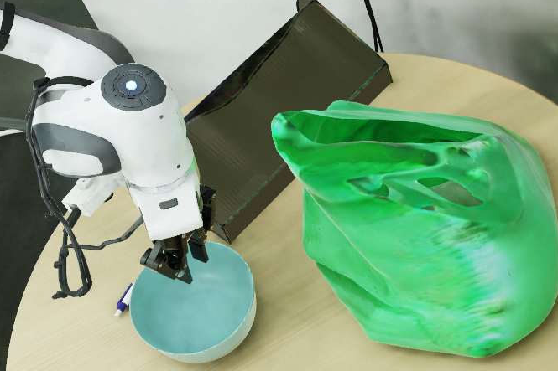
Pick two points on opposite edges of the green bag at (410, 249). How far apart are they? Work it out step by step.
Physical size ≈ 29.9 cm
Edges: (398, 346), (427, 113)
Size in the image = √((427 − 398)² + (346 − 113)²) = 235 px
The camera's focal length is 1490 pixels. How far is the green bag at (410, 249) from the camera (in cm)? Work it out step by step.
Distance from the camera = focal length × physical size ÷ size in the image = 1490 × 29.9 ÷ 235 = 189.6 cm
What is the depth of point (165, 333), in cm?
201.1
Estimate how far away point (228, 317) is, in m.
2.010
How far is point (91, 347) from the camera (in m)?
2.032
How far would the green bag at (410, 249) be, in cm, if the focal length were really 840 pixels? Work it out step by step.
Distance from the camera = focal length × physical size ÷ size in the image = 840 × 29.9 ÷ 235 = 106.9 cm
